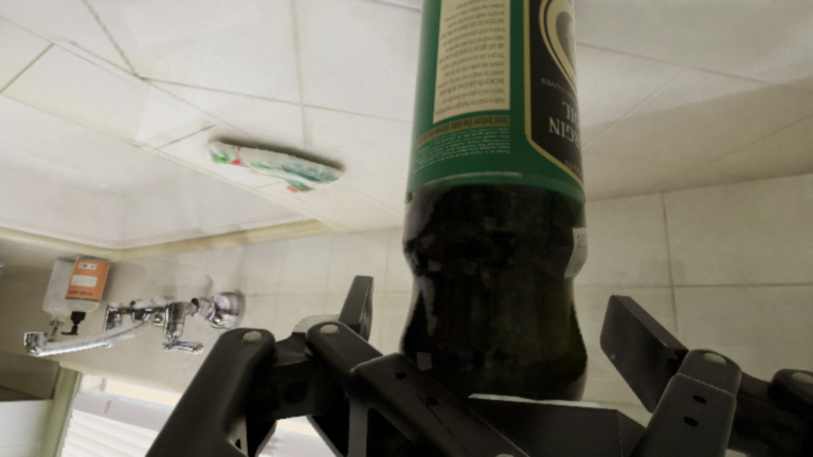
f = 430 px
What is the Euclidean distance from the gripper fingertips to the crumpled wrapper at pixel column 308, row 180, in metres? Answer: That's about 0.267 m.
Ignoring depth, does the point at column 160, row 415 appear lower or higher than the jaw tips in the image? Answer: The point at column 160, row 415 is lower in the image.
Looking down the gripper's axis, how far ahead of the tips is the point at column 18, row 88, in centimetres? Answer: Still 16.5 cm.
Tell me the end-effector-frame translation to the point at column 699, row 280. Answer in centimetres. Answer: It's 22.6 cm right, 8.1 cm down and 20.0 cm forward.
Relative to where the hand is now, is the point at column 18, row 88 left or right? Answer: Left, as far as I can tell.
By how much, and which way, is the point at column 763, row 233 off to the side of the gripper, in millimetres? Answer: Roughly 268 mm right for the point at column 763, row 233.
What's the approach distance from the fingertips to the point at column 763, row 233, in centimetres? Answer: 19.6 cm in the pointing direction.
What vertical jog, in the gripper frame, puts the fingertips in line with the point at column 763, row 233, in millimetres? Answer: It's 35 mm down in the gripper's frame.
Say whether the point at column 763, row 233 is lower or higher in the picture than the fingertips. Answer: In the picture, the point at column 763, row 233 appears higher than the fingertips.
